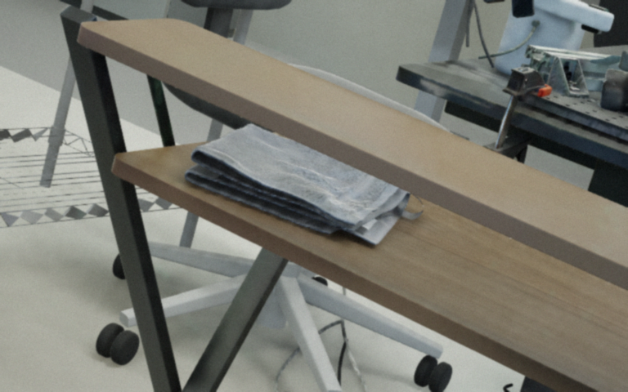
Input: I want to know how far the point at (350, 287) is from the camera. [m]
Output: 1.32
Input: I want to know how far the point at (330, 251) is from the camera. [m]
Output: 1.35
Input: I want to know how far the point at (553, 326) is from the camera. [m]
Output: 1.33
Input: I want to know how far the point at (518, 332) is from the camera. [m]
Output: 1.29
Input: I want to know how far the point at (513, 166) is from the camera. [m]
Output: 1.26
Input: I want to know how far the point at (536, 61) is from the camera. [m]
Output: 1.91
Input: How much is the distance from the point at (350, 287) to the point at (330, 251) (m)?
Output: 0.05
